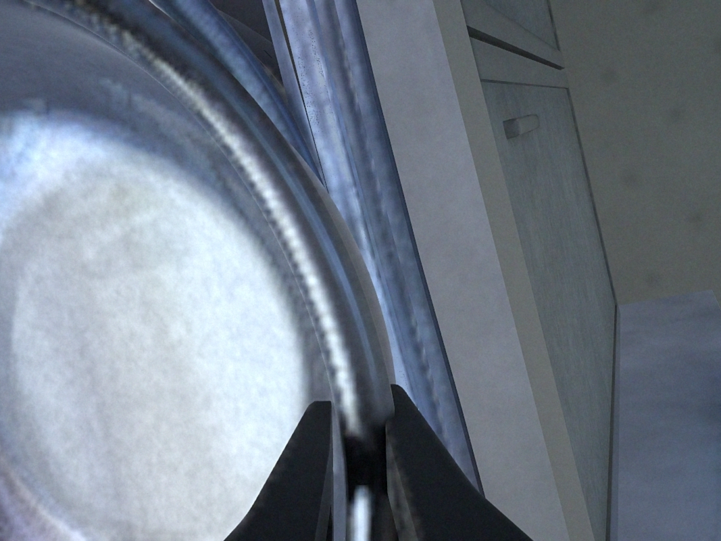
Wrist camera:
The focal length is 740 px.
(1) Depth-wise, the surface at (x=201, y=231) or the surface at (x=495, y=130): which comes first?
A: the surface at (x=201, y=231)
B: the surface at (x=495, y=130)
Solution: A
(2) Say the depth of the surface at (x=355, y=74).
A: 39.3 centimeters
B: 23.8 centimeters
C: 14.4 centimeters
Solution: B
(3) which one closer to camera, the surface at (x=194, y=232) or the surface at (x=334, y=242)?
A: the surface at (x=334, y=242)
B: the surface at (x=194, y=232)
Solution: A
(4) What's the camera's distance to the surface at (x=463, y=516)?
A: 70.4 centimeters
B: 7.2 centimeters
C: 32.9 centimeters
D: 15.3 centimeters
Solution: B
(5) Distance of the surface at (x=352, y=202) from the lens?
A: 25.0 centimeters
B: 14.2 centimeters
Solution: A
